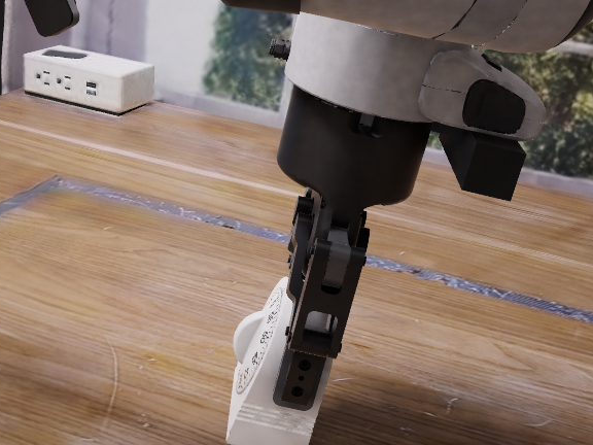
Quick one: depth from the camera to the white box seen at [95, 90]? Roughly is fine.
I'd say 1.13 meters.

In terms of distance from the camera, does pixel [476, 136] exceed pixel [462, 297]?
nope

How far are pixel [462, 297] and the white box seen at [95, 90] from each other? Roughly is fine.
It's about 0.54 meters.

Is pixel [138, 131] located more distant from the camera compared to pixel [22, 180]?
yep

